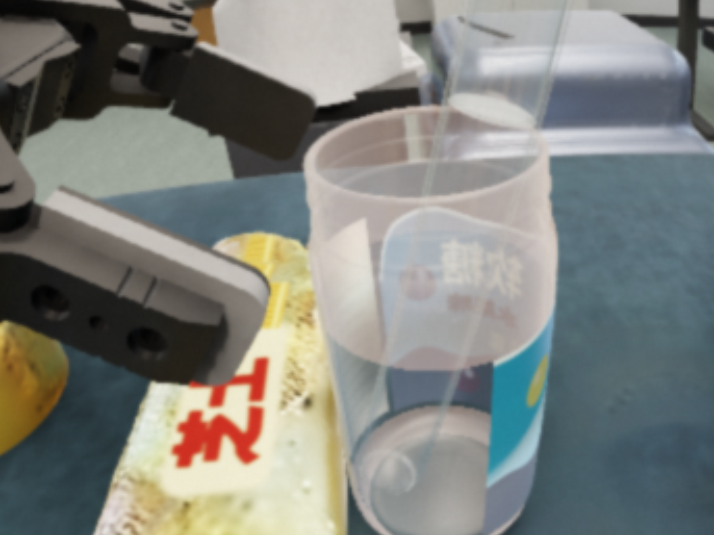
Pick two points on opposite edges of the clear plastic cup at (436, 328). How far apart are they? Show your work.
Actual size ≈ 5.0 cm
Endpoints: (322, 334), (553, 323)
Apparent size = √((553 - 322)² + (334 - 323)²) = 231 px
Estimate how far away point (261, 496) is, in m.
0.14
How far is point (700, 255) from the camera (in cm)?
26.2
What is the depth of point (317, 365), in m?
0.18
